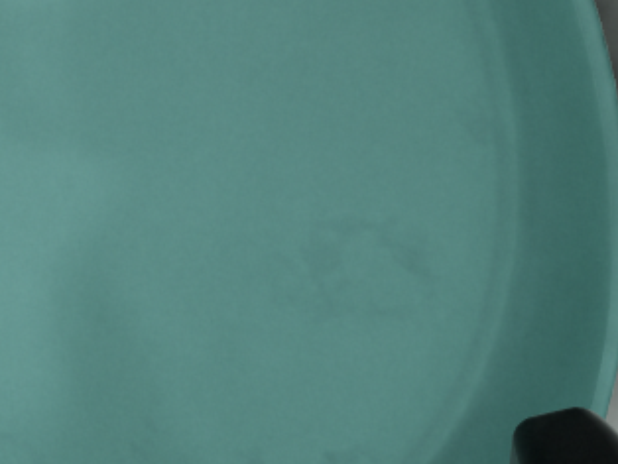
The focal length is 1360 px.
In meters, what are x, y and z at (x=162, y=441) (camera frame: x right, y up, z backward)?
(-0.025, -0.035, -0.228)

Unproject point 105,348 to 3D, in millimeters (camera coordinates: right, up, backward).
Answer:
(-34, -20, -225)

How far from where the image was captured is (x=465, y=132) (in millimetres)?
186

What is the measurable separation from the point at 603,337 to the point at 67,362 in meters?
0.099

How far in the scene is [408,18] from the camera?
184mm

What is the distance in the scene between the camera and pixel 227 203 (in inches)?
8.08

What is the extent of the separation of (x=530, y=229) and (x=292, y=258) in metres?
0.037

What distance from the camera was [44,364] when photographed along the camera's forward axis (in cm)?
23.2

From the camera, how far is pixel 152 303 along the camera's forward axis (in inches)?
8.58

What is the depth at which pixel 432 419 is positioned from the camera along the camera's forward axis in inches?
8.07

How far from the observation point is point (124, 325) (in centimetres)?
22.2

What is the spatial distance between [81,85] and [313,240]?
4.3 cm

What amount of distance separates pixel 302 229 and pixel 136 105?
0.103 feet

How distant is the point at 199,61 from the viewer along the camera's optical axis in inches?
7.80

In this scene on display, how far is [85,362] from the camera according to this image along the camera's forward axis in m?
0.228

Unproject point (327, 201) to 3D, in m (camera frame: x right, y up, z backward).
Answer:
(0.003, 0.004, -0.199)
